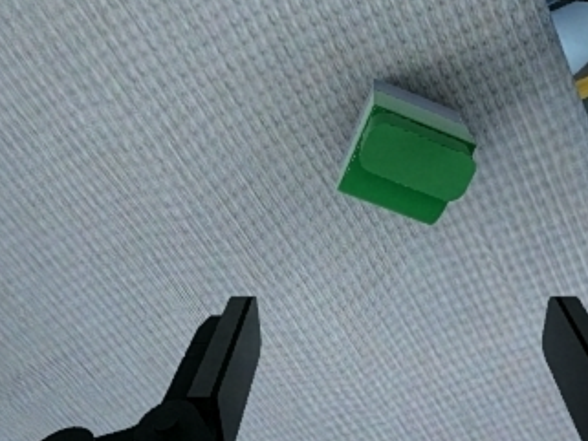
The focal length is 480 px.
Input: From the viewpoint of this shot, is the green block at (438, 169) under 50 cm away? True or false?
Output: true
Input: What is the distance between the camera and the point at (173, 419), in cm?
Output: 10.7 cm
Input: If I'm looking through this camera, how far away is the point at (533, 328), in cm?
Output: 38.8 cm
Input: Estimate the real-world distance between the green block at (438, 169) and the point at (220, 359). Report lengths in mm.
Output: 159 mm
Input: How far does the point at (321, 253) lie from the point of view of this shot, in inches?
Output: 15.3 in
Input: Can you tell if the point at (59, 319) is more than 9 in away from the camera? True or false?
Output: true
